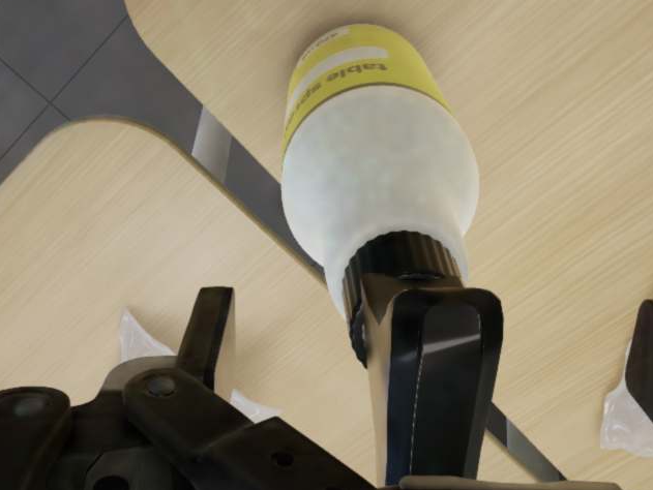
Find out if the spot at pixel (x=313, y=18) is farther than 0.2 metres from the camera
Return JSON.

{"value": true}

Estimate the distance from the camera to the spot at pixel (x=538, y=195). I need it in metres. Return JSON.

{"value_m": 0.387}

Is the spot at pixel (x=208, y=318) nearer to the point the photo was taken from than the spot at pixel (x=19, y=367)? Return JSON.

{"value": true}

